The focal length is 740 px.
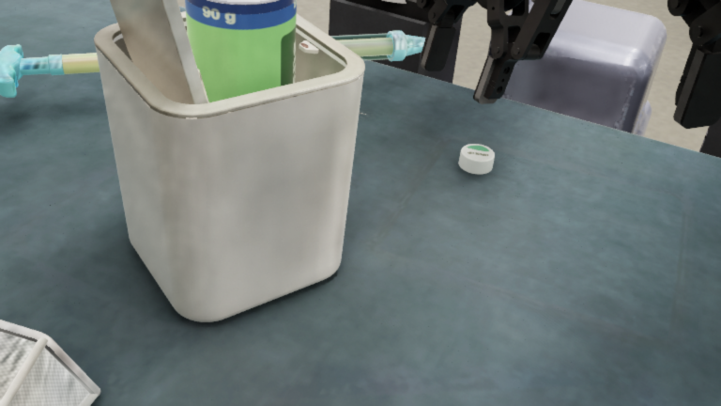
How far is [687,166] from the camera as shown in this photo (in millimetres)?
698

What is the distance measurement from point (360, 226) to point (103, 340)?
21.3 cm

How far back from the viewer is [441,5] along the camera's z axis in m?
0.59

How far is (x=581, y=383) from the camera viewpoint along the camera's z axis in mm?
470

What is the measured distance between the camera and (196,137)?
400 millimetres

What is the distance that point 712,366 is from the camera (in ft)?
1.60

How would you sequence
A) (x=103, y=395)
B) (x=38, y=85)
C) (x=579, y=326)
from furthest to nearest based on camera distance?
(x=38, y=85) → (x=579, y=326) → (x=103, y=395)

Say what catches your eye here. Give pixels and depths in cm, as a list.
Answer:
- small white cylinder (473,152): 66.5 cm
- white bin (272,179): 44.6 cm

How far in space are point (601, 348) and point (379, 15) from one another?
0.60 m

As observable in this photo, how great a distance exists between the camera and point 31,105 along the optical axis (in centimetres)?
70.9

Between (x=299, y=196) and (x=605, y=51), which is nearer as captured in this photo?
(x=299, y=196)

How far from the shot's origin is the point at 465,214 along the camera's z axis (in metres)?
0.61

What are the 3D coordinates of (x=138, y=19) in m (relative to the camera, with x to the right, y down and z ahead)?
(-0.125, -0.103, 0.418)

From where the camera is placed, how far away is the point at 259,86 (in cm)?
44.6

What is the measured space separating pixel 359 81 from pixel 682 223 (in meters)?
0.33

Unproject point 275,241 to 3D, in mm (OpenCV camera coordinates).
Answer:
(-55, 24, 477)

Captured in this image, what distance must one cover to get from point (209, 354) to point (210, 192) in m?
0.11
